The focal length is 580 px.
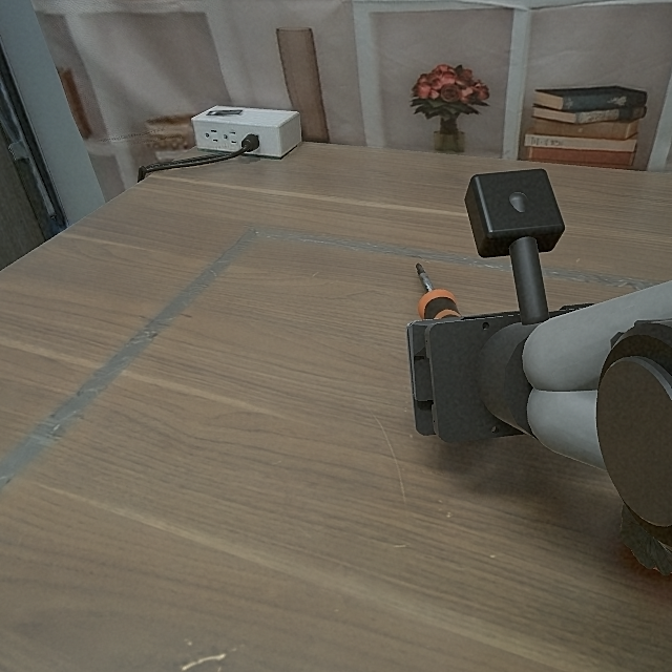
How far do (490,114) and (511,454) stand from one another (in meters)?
0.51

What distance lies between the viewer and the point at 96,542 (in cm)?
34.1

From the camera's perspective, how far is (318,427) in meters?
0.40

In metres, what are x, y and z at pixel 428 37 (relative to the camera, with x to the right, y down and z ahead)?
(0.112, -0.359, 0.696)

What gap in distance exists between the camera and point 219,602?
1.012 feet

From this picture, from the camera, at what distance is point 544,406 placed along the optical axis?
0.25 meters

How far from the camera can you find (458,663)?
27.9 cm

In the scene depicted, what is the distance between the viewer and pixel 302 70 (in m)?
0.77

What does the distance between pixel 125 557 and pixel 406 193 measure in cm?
51.3

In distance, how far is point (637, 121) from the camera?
2.222 feet

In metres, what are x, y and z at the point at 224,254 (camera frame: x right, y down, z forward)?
(-0.116, -0.085, 0.602)

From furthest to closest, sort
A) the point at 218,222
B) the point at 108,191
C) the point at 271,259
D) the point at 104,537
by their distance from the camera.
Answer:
the point at 108,191
the point at 218,222
the point at 271,259
the point at 104,537

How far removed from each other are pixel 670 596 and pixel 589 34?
1.930 ft

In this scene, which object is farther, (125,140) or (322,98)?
(125,140)

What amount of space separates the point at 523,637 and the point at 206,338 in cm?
32.3

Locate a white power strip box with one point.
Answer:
(256, 124)

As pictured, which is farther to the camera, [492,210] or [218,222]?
[218,222]

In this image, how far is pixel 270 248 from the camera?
0.61 m
